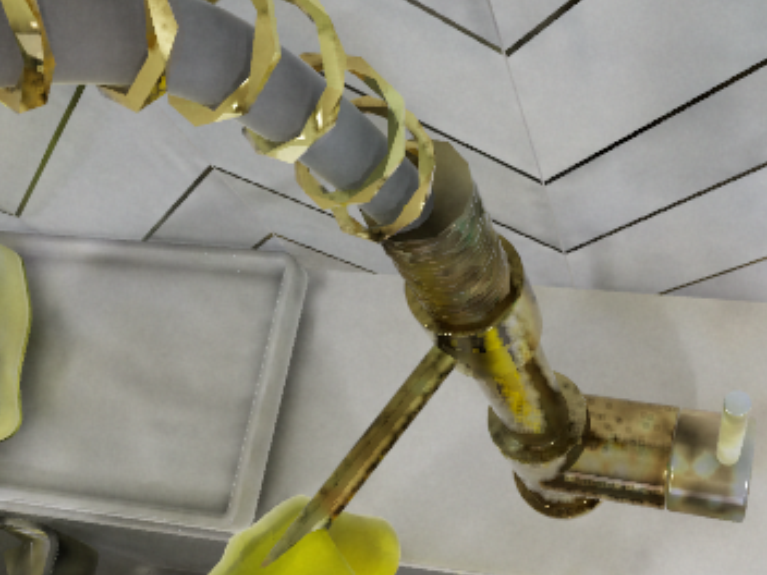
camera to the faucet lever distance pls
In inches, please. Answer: 15.0 inches
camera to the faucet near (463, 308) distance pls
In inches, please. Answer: 9.6 inches
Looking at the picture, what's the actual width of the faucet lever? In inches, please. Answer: 1.2 inches
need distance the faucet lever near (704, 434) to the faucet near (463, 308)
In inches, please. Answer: 6.6 inches
